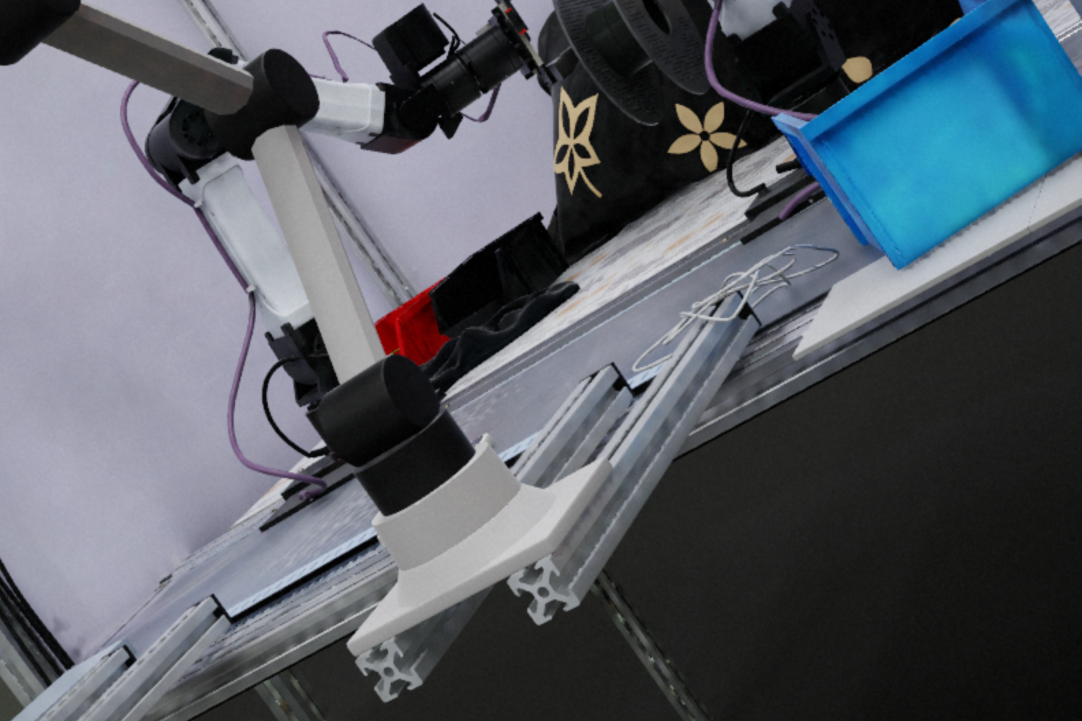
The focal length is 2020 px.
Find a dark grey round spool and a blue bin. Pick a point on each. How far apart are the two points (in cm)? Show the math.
Dark grey round spool: pixel (629, 70), depth ≈ 220.1 cm
Blue bin: pixel (895, 187), depth ≈ 128.3 cm
Gap across the image ≈ 24.0 cm
Depth gap = 220.1 - 128.3 = 91.8 cm
Distance = √(gap across the image² + depth gap²) = √(24.0² + 91.8²) = 94.9 cm
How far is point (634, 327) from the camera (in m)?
1.782
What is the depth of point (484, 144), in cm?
284.6
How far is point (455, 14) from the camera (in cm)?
278.7
